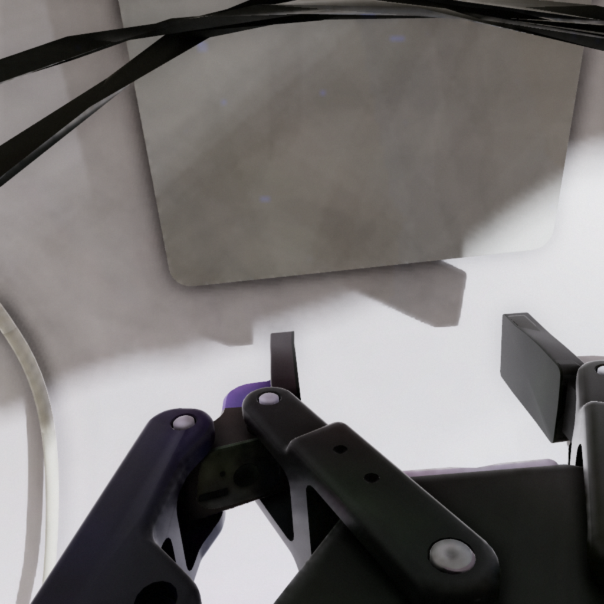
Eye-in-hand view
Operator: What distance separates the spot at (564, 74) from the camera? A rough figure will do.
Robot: About 14 centimeters.
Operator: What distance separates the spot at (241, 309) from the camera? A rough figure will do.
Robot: About 18 centimeters.
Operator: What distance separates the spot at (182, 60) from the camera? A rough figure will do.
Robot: About 13 centimeters.
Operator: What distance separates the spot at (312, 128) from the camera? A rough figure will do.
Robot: About 14 centimeters.
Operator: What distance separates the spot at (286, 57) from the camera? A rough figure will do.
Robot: About 14 centimeters.
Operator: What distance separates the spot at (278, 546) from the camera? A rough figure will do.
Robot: About 23 centimeters.
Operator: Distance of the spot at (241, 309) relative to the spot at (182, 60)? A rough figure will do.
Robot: About 8 centimeters.
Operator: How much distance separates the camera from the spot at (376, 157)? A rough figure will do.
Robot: About 15 centimeters.
